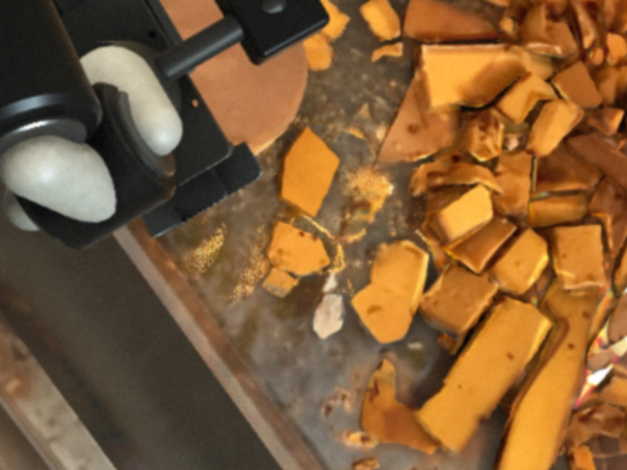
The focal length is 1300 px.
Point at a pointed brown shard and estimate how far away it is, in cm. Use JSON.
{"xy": [406, 131], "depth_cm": 103.3}
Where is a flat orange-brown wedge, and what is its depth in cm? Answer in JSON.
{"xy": [443, 14], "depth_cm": 106.8}
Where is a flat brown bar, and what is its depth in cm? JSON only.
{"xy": [599, 155], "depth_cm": 105.2}
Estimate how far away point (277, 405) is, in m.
0.952
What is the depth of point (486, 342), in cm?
100.7
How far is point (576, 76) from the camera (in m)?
1.057
